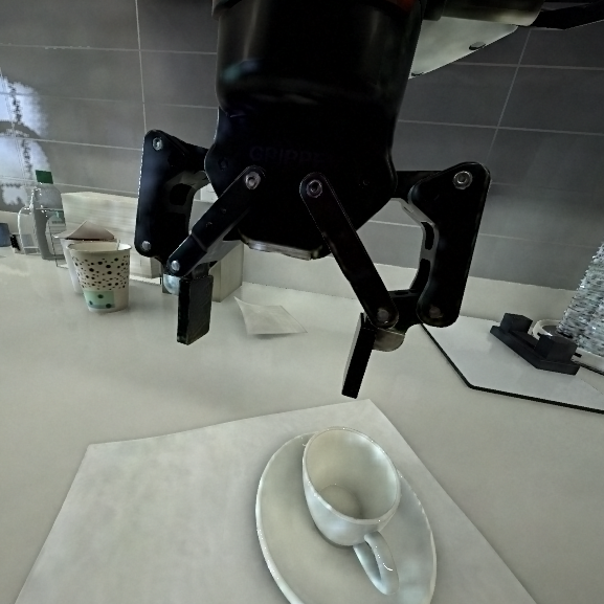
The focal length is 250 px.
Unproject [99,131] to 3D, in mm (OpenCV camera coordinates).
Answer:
(-531, -448, 600)

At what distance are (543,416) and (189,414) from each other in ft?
1.403

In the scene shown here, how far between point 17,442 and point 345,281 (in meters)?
0.599

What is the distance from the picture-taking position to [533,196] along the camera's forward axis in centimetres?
55.3

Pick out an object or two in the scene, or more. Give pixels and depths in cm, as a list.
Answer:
- napkin [278,325]: 44.8 cm
- white board [504,367]: 42.1 cm
- patterned paper cup [109,277]: 39.7 cm
- white cup [367,501]: 18.6 cm

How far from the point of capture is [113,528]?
16.1cm

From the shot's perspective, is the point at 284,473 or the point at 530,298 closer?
the point at 284,473

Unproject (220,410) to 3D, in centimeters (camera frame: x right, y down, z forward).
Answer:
(-8.9, 11.5, 26.4)

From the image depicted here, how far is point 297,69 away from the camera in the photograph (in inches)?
2.66

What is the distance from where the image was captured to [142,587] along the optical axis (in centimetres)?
14.1

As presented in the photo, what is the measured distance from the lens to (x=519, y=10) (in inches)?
3.11

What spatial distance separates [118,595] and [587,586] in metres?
0.291

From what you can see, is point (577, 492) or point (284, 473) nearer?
point (284, 473)

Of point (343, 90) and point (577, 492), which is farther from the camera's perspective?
point (577, 492)

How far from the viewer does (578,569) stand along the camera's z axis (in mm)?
188

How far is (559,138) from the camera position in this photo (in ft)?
1.683

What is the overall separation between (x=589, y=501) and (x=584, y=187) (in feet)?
2.005

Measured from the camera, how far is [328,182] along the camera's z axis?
0.091 m
